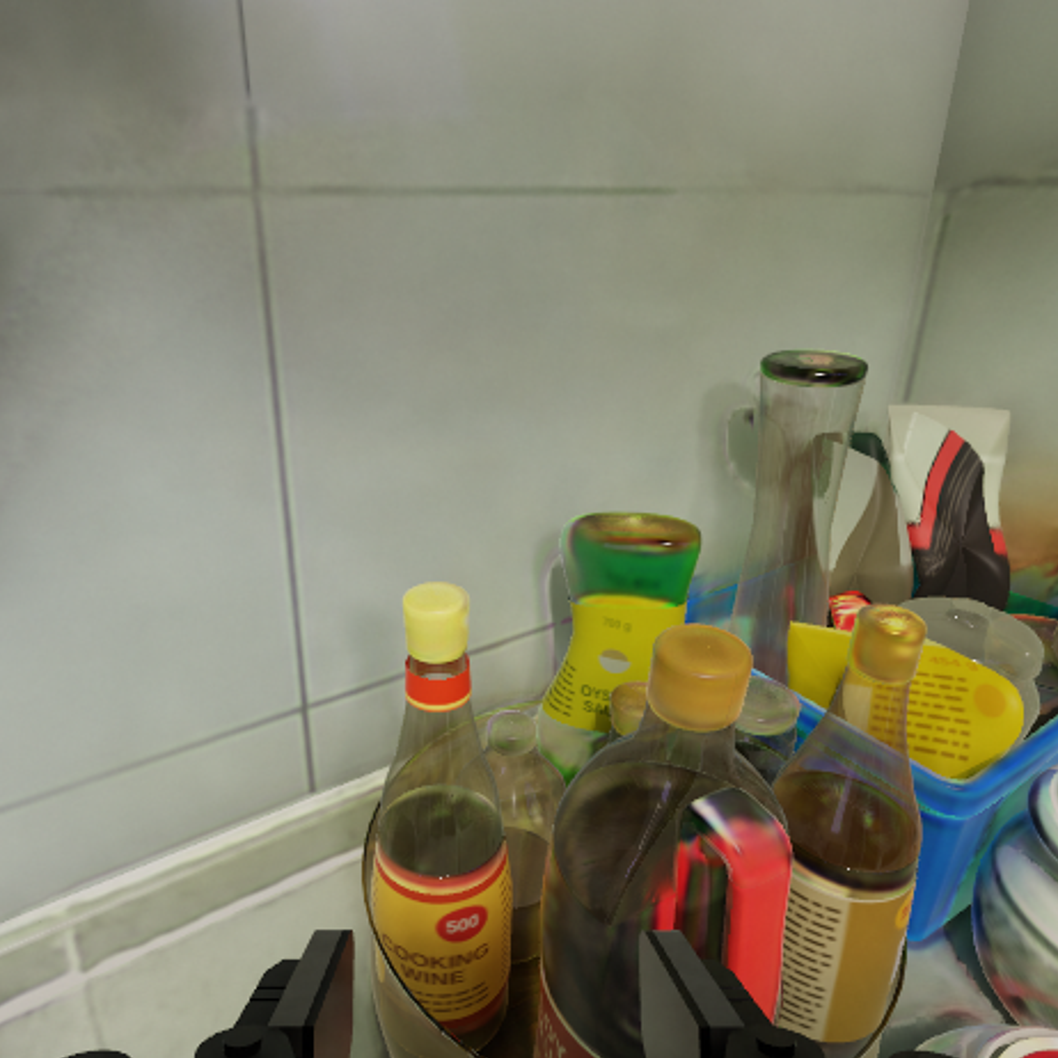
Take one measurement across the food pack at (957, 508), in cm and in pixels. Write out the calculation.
Actual size ~ 7.1 cm
Opposite edges: (902, 508), (997, 508)
Size in the image = 997 - 902 = 95 px
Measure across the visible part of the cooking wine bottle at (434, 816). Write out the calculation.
Actual size ~ 5.6 cm
Opposite edges: (380, 816), (501, 816)
Size in the image = 501 - 380 = 121 px
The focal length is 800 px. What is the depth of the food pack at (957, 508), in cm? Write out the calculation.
Depth = focal length * actual size / size in the image = 800 * 7.1 / 95 = 59.8 cm
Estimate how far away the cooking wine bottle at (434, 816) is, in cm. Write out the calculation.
Depth = focal length * actual size / size in the image = 800 * 5.6 / 121 = 37.0 cm
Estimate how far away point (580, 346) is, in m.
0.532
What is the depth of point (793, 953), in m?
0.370
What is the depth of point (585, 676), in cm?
50.9
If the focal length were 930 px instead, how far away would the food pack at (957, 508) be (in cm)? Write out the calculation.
Depth = focal length * actual size / size in the image = 930 * 7.1 / 95 = 69.5 cm
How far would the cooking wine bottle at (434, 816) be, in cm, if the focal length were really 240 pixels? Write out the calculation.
Depth = focal length * actual size / size in the image = 240 * 5.6 / 121 = 11.1 cm
